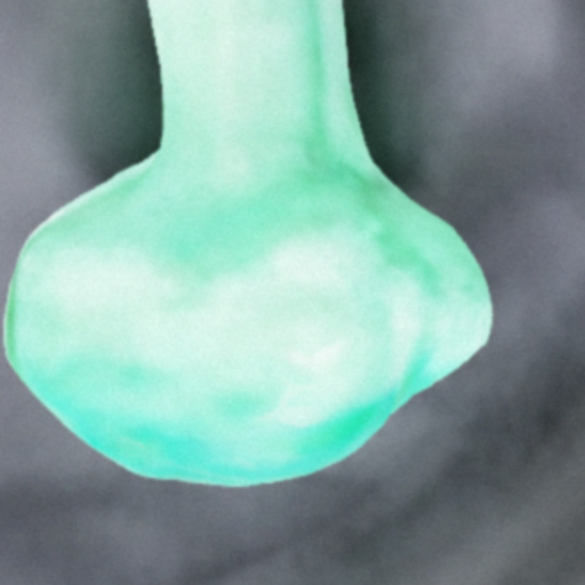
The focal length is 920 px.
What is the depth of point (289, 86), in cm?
10.0
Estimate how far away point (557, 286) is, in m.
0.15
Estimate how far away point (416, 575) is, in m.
0.17
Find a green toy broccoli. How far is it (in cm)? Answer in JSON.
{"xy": [247, 336], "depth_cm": 8.6}
